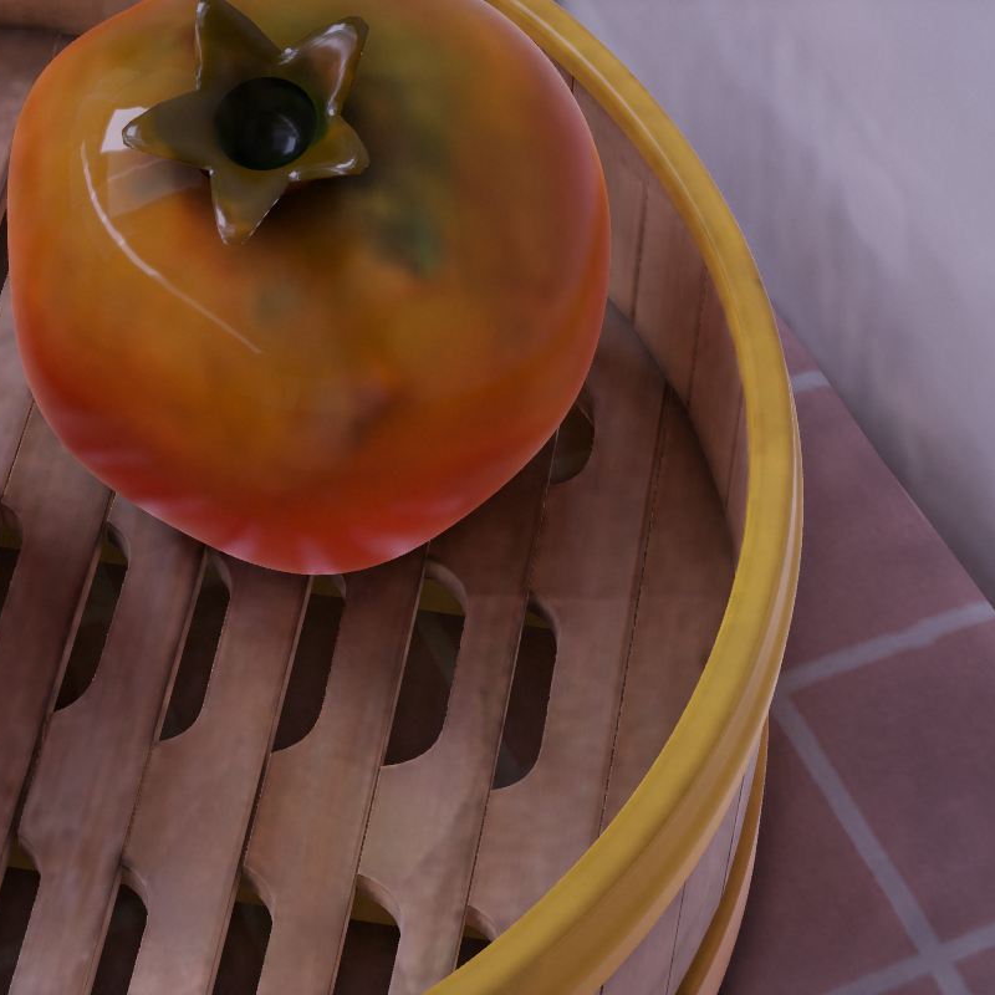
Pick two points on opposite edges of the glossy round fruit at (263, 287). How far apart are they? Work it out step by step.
Real span: about 7.1 cm
Endpoints: (9, 287), (608, 287)
Span in pixels = 608 - 9 = 599 px
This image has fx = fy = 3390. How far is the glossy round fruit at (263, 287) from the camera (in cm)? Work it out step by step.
Distance = focal length * real span / span in pixels = 3390 * 7.1 / 599 = 40.2 cm
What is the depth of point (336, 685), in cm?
43.2
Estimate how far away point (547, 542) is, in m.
0.449
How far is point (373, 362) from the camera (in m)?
0.391
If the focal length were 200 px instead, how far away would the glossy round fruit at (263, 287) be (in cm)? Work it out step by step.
Distance = focal length * real span / span in pixels = 200 * 7.1 / 599 = 2.4 cm
